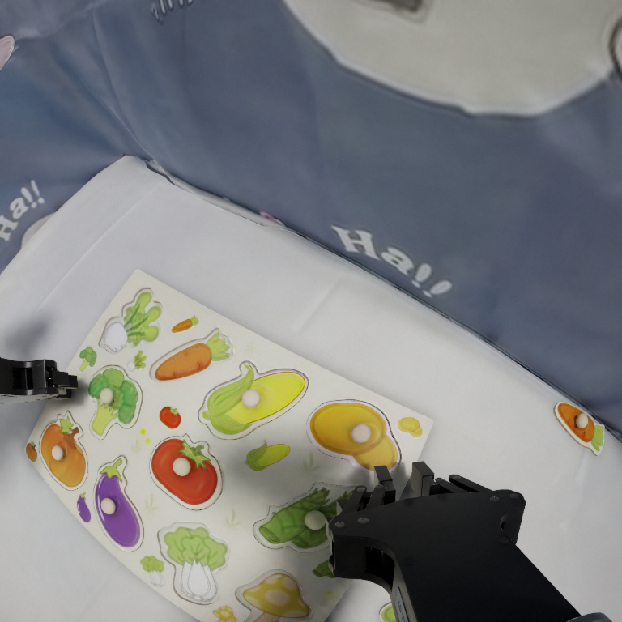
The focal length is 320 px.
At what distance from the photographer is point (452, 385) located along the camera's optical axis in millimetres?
224

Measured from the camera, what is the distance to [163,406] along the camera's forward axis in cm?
22.0

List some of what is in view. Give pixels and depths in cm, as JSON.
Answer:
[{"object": "vegetable puzzle board", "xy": [156, 320], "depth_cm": 25.8}]

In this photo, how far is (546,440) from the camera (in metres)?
0.195

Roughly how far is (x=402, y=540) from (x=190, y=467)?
0.161 m

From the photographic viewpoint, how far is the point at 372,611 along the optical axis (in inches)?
5.83

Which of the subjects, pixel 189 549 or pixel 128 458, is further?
pixel 128 458

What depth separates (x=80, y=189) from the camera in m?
0.372

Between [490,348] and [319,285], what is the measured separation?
157 millimetres

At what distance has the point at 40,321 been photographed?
0.267 m

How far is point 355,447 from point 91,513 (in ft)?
0.726

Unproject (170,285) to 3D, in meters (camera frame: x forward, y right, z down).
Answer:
(0.278, -0.132, -0.024)

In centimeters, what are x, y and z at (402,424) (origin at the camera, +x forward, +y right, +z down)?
(20.8, 6.5, 8.1)

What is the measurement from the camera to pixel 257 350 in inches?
9.43

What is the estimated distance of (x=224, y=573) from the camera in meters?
0.161

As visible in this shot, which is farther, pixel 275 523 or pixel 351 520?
pixel 275 523

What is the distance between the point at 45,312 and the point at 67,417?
0.139m
